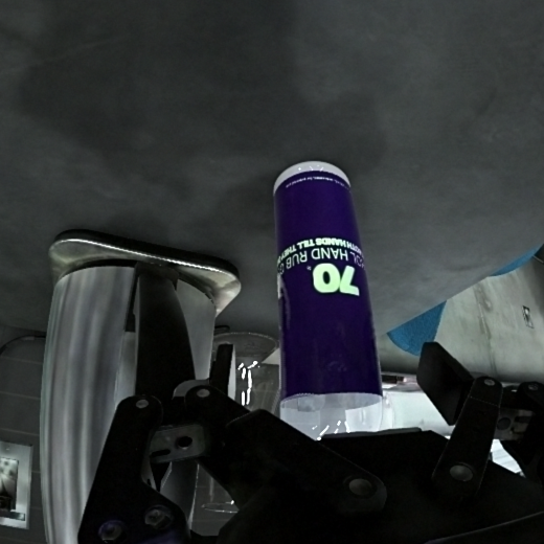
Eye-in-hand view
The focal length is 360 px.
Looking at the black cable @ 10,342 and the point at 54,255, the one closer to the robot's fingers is the point at 54,255.
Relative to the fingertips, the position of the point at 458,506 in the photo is lower.
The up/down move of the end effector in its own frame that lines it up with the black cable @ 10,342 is 100 millimetres down.
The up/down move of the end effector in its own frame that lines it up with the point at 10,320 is 76 millimetres down.
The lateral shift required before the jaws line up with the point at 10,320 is 357 millimetres left.
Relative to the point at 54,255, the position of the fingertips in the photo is lower.
